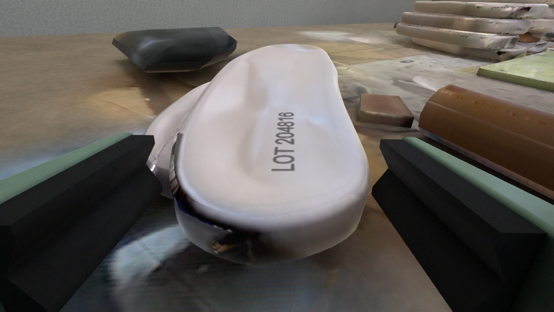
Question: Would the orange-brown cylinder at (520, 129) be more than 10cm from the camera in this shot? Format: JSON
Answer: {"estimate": true}

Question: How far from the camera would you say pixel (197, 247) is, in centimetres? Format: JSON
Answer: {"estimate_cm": 11.1}

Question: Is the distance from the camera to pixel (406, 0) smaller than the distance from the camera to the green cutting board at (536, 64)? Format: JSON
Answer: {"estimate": false}

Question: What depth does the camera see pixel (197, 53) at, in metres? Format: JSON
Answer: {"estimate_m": 0.261}

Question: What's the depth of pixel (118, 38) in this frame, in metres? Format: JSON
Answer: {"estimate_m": 0.368}

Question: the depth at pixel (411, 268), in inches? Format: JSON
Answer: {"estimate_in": 4.1}

